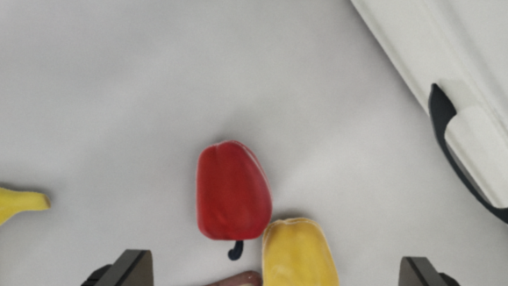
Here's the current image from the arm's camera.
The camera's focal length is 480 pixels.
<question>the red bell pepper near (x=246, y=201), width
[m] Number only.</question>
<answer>0.061</answer>
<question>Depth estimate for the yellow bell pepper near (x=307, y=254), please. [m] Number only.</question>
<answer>0.378</answer>
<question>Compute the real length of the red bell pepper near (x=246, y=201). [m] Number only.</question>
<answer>0.097</answer>
